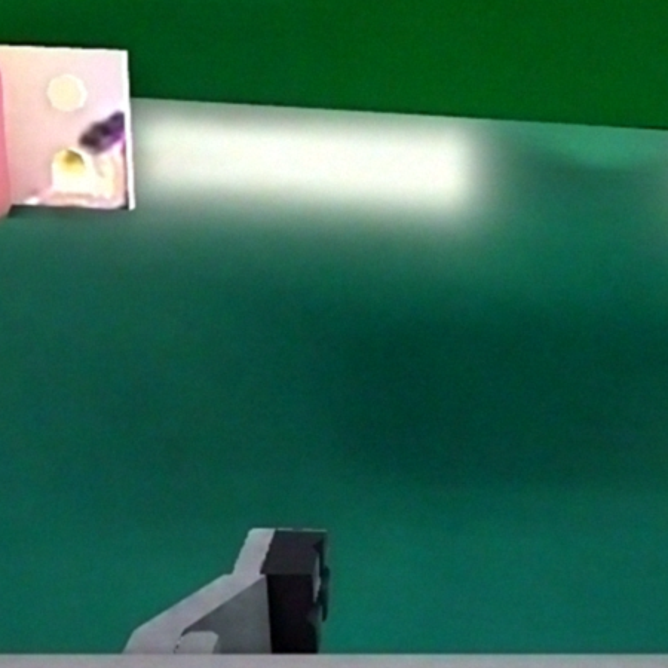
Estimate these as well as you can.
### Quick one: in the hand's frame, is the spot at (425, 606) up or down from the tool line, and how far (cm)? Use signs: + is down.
+5.7

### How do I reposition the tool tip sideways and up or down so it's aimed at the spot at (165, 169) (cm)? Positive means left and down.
(+8.8, -6.5)

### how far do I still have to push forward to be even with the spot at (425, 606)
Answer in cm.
6.2

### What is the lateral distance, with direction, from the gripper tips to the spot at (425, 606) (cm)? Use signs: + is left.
+2.3

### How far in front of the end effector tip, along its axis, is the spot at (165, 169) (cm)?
7.1

